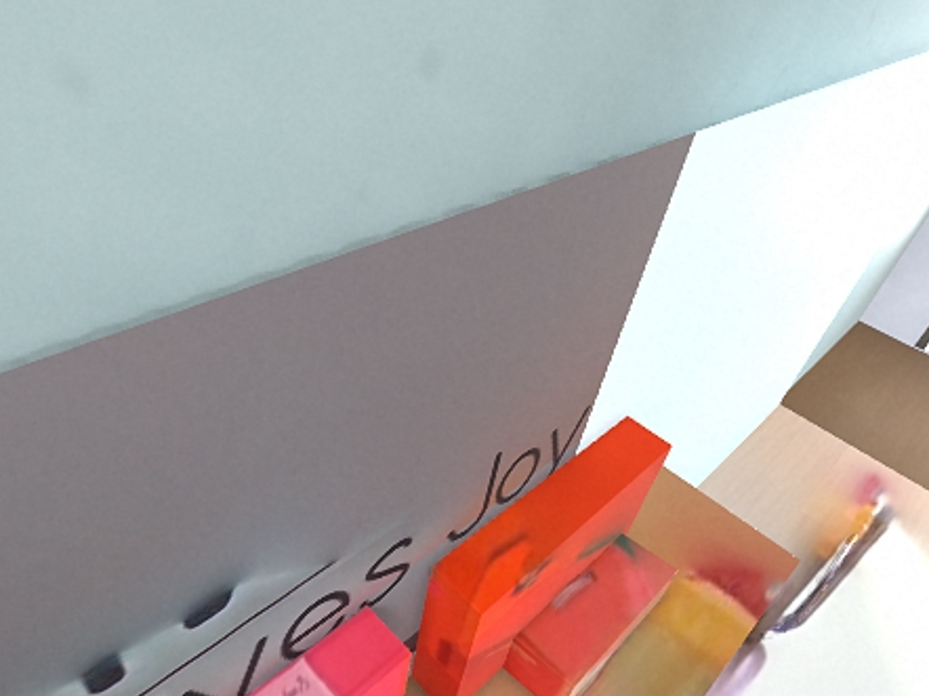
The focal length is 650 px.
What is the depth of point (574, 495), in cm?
107.2
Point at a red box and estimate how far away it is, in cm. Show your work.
Location: (616, 577)
Edge pixels: (525, 688), (647, 550)
Apparent span = sqrt((647 - 525)^2 + (688 - 550)^2) = 184 px
Real span: about 35.8 cm
Distance from the camera = focal length * real span / apparent span = 650 * 35.8 / 184 = 126.5 cm
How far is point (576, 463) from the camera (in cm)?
112.6
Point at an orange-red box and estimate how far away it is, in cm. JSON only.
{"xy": [532, 528], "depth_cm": 101.0}
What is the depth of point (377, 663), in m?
0.795
